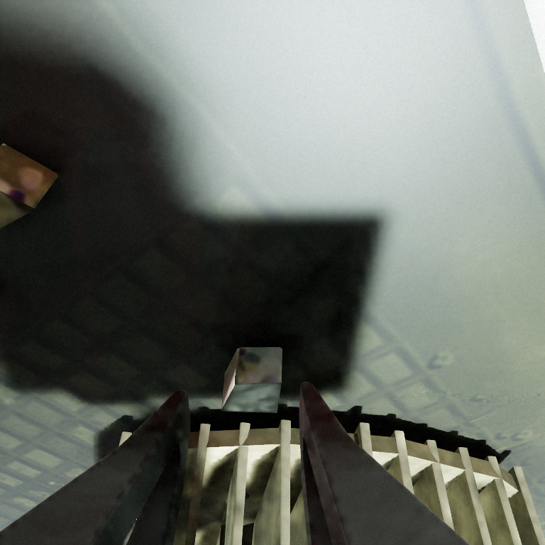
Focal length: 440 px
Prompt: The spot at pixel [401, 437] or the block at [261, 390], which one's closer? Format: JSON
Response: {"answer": "block at [261, 390]"}

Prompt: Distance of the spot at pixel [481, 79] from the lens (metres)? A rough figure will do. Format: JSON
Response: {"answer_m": 0.09}

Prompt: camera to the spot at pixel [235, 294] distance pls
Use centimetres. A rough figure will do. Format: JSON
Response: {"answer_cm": 13}

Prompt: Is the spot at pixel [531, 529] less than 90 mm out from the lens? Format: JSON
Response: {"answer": false}

